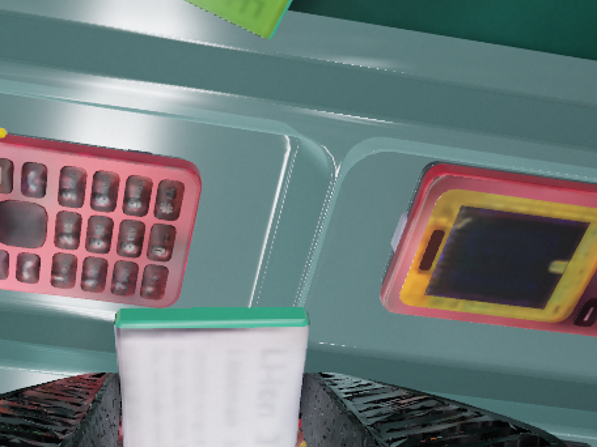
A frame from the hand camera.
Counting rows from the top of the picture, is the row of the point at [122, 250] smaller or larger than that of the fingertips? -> smaller
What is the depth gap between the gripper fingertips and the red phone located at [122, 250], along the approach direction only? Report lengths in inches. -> 3.2 in
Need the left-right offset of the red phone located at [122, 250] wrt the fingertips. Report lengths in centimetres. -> 2.3 cm to the left
